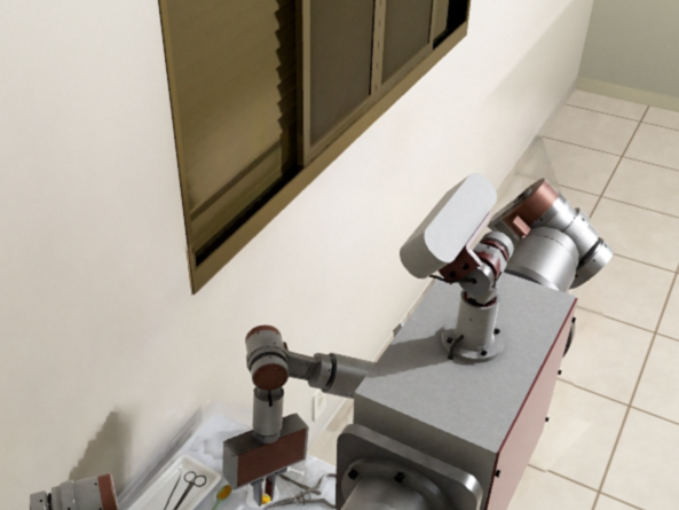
range the surface at (285, 370) to the surface at (263, 158):
0.67 m
depth at the surface at (285, 370):
1.35 m
the surface at (510, 233) z distance from camera:
1.33 m
range to the surface at (447, 394):
0.89 m
sensor-to-surface at (284, 128) distance:
1.90 m
